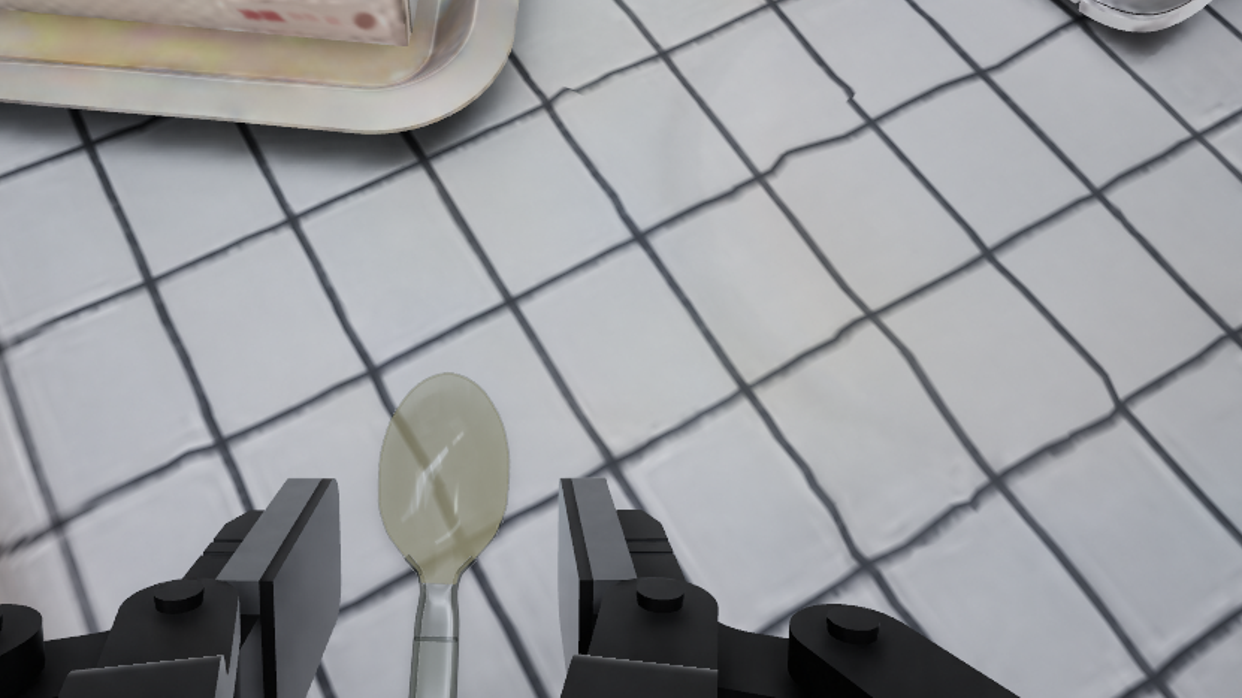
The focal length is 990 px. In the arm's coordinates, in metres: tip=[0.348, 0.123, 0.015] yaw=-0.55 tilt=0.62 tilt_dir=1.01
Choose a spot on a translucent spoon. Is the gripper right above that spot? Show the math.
Translucent spoon: at (428, 458)
Where the gripper would land: (464, 631)
Error right in the picture ≈ -0.009 m
Error up in the picture ≈ 0.036 m
Picture right, in the arm's axes = (cos(yaw), sin(yaw)) = (cos(-0.55), sin(-0.55)) = (0.853, -0.523)
Picture up, in the arm's axes = (-sin(yaw), cos(yaw)) = (0.523, 0.853)
Move = error right × picture right + error up × picture up = -0.009 × (0.853, -0.523) + 0.036 × (0.523, 0.853) = (0.011, 0.035) m
Target = tip + move = (0.348, 0.123) + (0.011, 0.035) = (0.359, 0.158) m
Length of the move = √(0.011² + 0.035²) = 0.037 m
Lined up (within 0.02 m)? 0.037 ≥ 0.02, so no
